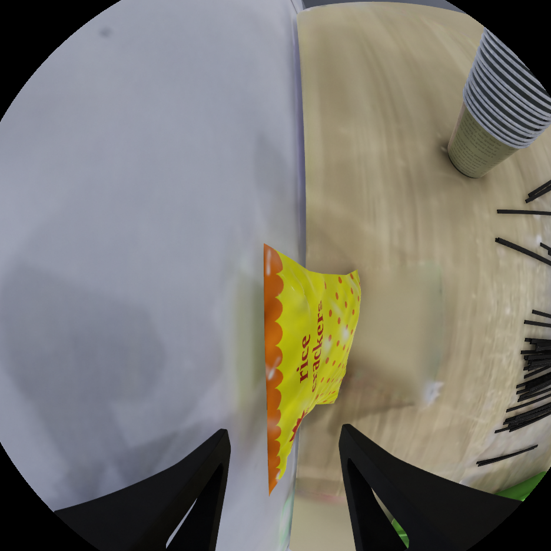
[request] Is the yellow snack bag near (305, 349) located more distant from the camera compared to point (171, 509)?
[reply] Yes.
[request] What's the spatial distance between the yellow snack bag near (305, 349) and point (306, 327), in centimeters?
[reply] About 1.2 centimeters.
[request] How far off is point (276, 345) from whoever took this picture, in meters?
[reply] About 0.097 meters.
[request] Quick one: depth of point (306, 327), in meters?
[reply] About 0.109 meters.
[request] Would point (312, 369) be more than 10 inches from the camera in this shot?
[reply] No.
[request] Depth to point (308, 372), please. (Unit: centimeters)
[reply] About 11.1 centimeters.
